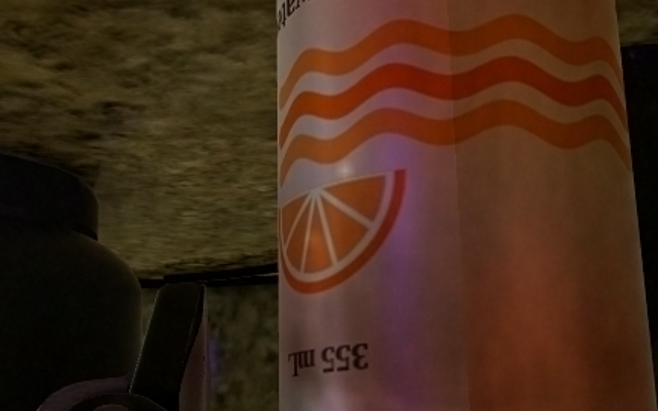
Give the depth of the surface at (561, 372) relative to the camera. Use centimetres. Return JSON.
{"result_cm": 14.7}
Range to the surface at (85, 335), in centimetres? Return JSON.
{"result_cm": 34.6}
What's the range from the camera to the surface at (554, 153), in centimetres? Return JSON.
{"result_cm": 15.6}
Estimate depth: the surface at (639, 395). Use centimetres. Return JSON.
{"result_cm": 15.6}
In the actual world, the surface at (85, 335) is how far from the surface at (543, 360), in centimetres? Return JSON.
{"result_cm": 23.3}
